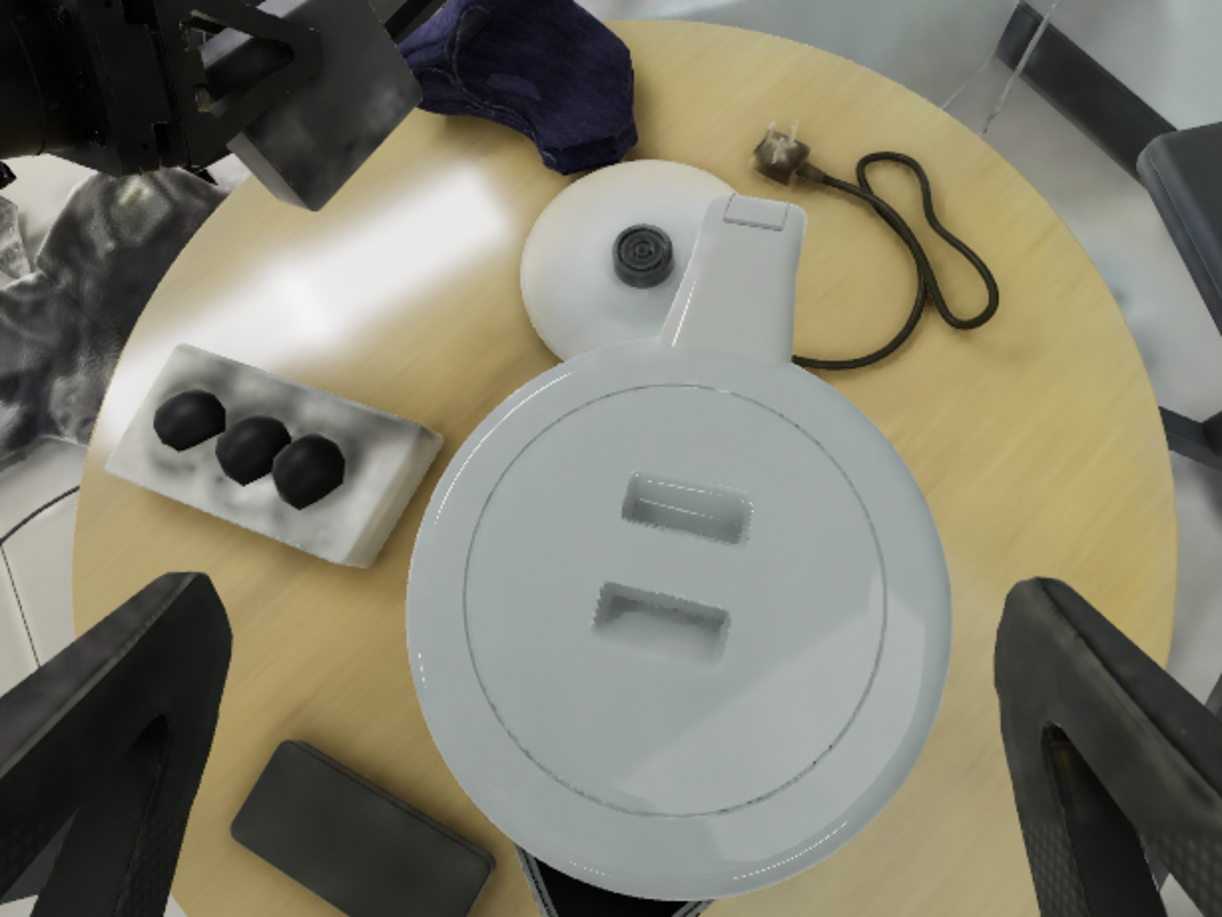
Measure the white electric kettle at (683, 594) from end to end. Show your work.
Real span ~ 12.9 cm
Edge pixels: (557, 364), (828, 857)
Apparent span = sqrt((828 - 557)**2 + (857 - 364)**2) = 563 px
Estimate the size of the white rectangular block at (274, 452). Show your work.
Real span ~ 16.0 cm
Edge pixels: (142, 400), (406, 505)
Apparent span = sqrt((406 - 142)**2 + (505 - 400)**2) = 284 px
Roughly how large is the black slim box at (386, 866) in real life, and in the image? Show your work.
Real span ~ 11.8 cm
Edge pixels: (253, 785), (468, 916)
Apparent span = sqrt((468 - 253)**2 + (916 - 785)**2) = 252 px
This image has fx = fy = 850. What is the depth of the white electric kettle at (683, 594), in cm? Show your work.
Distance = focal length * real span / apparent span = 850 * 12.9 / 563 = 19.5 cm
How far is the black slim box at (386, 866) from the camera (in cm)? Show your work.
Distance = focal length * real span / apparent span = 850 * 11.8 / 252 = 39.8 cm
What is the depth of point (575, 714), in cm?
19.1
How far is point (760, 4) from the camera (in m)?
1.044
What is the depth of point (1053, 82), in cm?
130.9
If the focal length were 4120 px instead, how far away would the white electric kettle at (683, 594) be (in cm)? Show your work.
Distance = focal length * real span / apparent span = 4120 * 12.9 / 563 = 94.4 cm
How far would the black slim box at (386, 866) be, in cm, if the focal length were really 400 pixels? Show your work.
Distance = focal length * real span / apparent span = 400 * 11.8 / 252 = 18.7 cm
